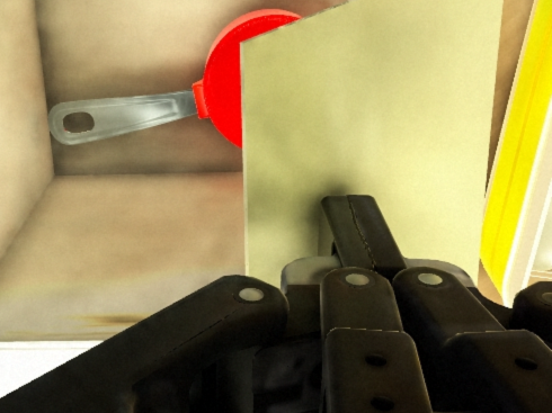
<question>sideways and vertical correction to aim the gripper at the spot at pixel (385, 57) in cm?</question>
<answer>Right 0.8 cm / up 4.0 cm</answer>
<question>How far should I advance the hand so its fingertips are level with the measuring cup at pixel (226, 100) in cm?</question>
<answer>17.9 cm</answer>
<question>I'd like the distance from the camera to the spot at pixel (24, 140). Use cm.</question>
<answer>31.0 cm</answer>
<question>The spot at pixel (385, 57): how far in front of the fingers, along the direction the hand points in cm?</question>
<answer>0.9 cm</answer>
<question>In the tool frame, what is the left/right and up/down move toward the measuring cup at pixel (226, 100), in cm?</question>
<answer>Left 2.4 cm / down 1.4 cm</answer>
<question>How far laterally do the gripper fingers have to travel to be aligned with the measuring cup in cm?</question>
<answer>Left 2.4 cm</answer>
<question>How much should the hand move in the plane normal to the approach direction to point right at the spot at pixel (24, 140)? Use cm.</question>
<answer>Left 11.1 cm / down 2.1 cm</answer>
